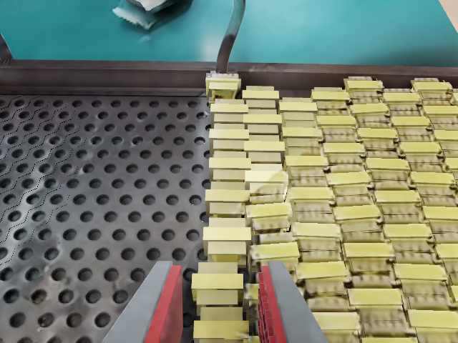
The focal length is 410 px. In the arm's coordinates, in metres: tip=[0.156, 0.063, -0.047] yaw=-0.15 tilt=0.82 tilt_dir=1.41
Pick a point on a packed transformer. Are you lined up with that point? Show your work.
Packed transformer: pixel (389, 192)
Going straight down, the gripper lands at: (220, 315)
Gap right in the picture: about 0.067 m
Gap up in the picture: about 0.049 m
Picture right, in the arm's axes = (cos(yaw), sin(yaw)) = (cos(-0.15), sin(-0.15)) = (0.989, -0.149)
Picture up, in the arm's axes = (-sin(yaw), cos(yaw)) = (0.149, 0.989)
Move = gap right * picture right + gap up * picture up = 0.067 * (0.989, -0.149) + 0.049 * (0.149, 0.989) = (0.074, 0.038) m
New position = tip + move = (0.156, 0.063) + (0.074, 0.038) = (0.230, 0.101) m
Length of the move = sqrt(0.074^2 + 0.038^2) = 0.083 m
Lined up (within 0.02 m)? 0.083 >= 0.02, so no
